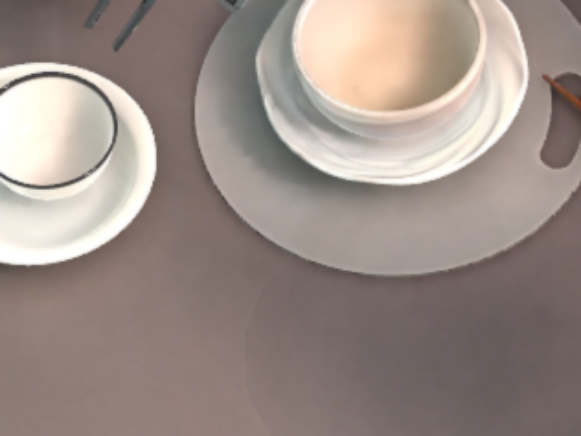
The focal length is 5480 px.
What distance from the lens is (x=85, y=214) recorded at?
4.50 m

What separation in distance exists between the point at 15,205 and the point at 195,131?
165mm

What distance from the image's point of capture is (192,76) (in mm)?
4581

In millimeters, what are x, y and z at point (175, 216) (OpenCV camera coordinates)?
(-94, -1, 4504)

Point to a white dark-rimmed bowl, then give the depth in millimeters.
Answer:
[72, 127], 4529 millimeters

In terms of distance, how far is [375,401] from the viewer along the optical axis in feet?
14.42

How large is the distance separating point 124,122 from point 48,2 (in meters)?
0.17

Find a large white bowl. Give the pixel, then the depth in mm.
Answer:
(388,46), 4553 mm

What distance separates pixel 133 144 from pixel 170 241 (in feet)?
0.29

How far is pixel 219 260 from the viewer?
4.48 metres

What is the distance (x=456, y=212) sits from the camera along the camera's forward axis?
4486 millimetres

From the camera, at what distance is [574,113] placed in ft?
14.89

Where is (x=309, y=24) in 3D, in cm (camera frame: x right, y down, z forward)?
(1.6, -15.9, 451.5)

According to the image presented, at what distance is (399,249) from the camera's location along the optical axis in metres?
4.47

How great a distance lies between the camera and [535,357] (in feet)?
14.47

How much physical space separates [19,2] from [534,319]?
540 mm
